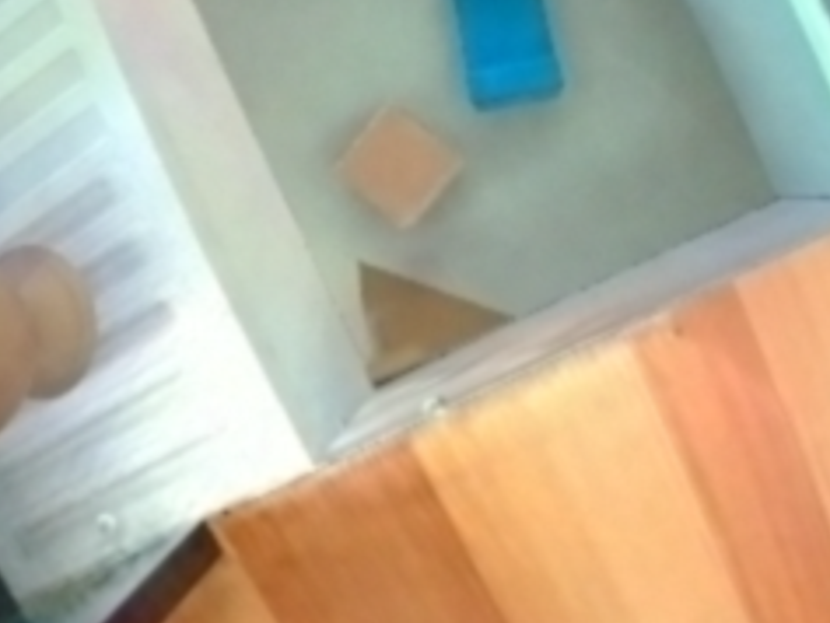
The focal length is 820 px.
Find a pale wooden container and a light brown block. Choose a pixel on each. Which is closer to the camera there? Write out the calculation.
Pale wooden container: pixel (47, 327), depth ≈ 18.8 cm
Light brown block: pixel (390, 173), depth ≈ 25.0 cm
Comparison: 18.8 < 25.0
Closer to the camera: pale wooden container
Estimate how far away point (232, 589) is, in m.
0.215
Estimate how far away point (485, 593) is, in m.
0.213
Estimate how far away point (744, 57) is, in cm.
23.9
